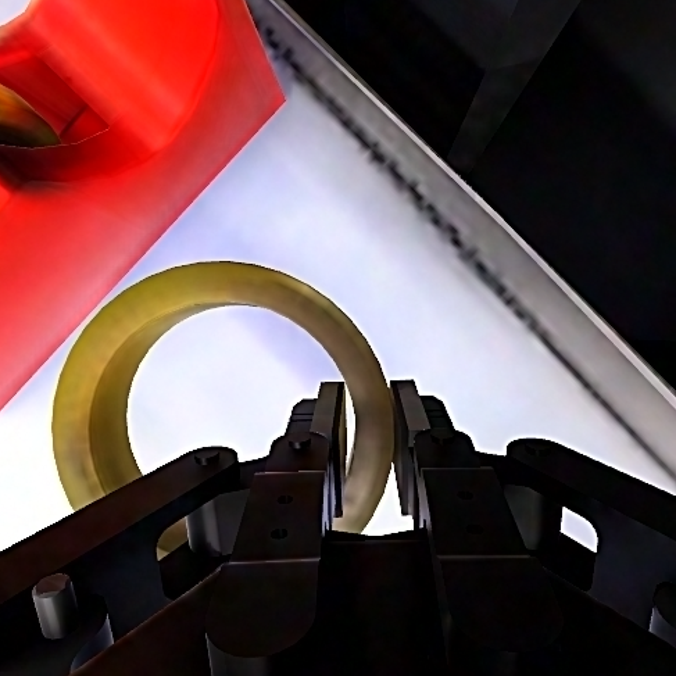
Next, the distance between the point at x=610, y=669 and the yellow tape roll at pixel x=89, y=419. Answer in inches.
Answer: 5in
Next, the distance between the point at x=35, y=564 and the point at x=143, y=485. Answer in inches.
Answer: 1in
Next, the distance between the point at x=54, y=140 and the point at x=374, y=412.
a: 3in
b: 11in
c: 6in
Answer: c
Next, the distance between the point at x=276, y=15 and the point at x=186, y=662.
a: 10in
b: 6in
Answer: a
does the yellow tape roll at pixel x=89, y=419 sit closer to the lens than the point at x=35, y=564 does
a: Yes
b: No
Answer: b
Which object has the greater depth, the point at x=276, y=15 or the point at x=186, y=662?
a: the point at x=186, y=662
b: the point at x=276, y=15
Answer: b
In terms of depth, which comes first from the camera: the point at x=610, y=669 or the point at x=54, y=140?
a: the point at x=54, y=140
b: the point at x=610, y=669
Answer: b
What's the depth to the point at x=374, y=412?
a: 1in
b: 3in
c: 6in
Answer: c
